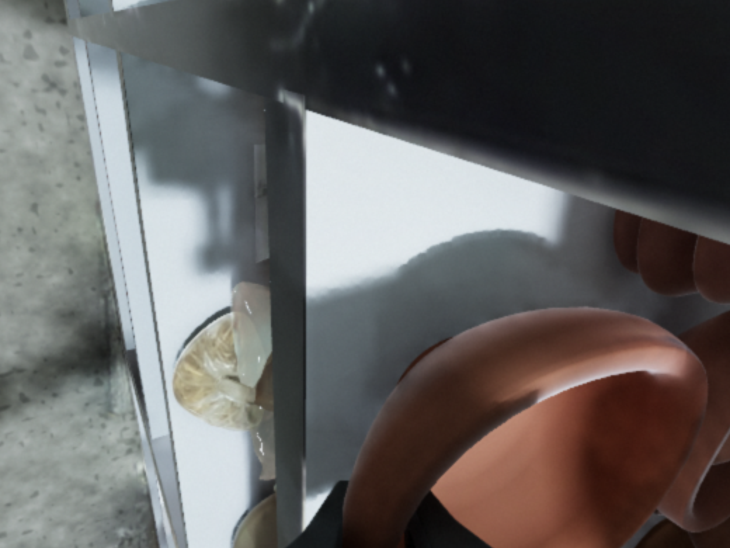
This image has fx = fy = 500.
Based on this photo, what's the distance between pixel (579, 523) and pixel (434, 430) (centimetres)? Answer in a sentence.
The straight-line distance between pixel (579, 523) and pixel (434, 430) is 9.8 centimetres.
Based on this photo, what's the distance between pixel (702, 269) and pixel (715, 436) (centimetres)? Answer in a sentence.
The straight-line distance between pixel (702, 269) and pixel (715, 436) is 7.2 centimetres.
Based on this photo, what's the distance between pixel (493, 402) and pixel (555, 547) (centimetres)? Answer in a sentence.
The straight-line distance between pixel (493, 402) and pixel (555, 547) is 9.7 centimetres.
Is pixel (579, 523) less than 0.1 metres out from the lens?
No.
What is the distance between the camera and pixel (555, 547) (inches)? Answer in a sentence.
Pixel (555, 547) has a depth from the camera of 6.3 inches.
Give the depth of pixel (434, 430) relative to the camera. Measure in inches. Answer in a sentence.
The distance between the lens and pixel (434, 430) is 3.8 inches.
